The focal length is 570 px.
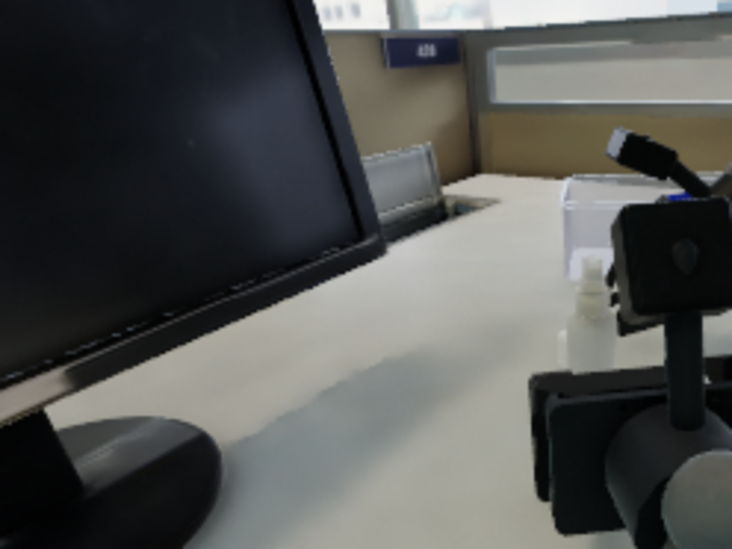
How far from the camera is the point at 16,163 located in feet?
1.16

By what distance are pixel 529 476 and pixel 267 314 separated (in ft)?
1.33

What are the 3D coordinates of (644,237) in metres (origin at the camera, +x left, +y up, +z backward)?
(-0.103, 0.013, -0.186)

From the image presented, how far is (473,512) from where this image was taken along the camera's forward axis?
12.58 inches

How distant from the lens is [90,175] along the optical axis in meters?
0.38

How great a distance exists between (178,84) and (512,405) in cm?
30.6

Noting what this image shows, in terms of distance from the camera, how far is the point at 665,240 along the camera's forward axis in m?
0.18

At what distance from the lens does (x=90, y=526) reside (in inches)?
14.53

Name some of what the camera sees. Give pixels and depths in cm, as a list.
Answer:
- white spray bottle [591, 343]: 35.0 cm
- navy number plate [438, 51]: 118.6 cm
- cable hatch tray [458, 202]: 107.9 cm

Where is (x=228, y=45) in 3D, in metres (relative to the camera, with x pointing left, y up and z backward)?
(0.072, 0.143, -0.438)

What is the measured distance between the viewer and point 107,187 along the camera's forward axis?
0.38 meters

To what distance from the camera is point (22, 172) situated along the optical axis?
1.165 feet

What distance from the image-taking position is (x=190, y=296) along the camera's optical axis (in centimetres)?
40.4
